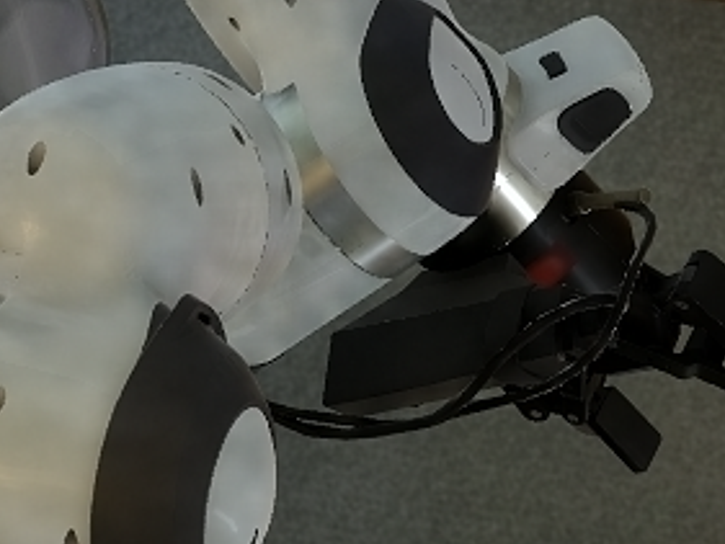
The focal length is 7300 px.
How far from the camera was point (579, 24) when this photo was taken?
3.167 m

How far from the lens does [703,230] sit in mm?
4157

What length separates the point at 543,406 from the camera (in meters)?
3.257

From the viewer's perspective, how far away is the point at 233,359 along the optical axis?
2.670m

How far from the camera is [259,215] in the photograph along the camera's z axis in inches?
109.29

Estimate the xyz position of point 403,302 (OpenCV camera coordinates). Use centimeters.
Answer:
(1.8, 1.3, 314.9)

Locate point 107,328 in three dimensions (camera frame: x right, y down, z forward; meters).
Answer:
(-0.093, 0.021, 2.668)

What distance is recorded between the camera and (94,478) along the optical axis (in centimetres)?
263.1

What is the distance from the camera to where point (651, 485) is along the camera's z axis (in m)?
4.109

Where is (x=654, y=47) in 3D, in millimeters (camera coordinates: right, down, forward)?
(168, -129, 4196)

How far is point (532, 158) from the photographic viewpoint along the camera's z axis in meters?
3.118

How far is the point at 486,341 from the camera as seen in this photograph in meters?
3.082
